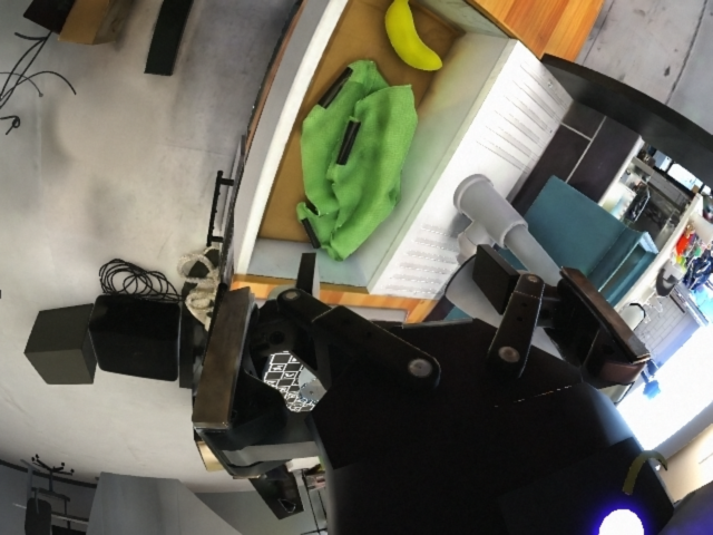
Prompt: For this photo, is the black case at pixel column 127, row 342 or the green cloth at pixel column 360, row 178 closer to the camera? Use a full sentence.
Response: In this photo, of the black case at pixel column 127, row 342 and the green cloth at pixel column 360, row 178, the one closer to the camera is the green cloth.

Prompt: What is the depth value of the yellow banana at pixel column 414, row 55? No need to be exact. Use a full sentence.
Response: The range from the camera to the yellow banana at pixel column 414, row 55 is 25 centimeters.

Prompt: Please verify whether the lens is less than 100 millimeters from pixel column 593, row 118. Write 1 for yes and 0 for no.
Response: 0

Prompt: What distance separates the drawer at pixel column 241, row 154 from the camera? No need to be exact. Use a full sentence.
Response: Looking through the camera, the drawer at pixel column 241, row 154 is about 58 centimeters away.

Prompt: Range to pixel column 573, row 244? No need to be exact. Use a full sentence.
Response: Pixel column 573, row 244 appears at a camera distance of 23 centimeters.

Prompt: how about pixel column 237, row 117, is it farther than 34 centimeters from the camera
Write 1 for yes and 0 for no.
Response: 1

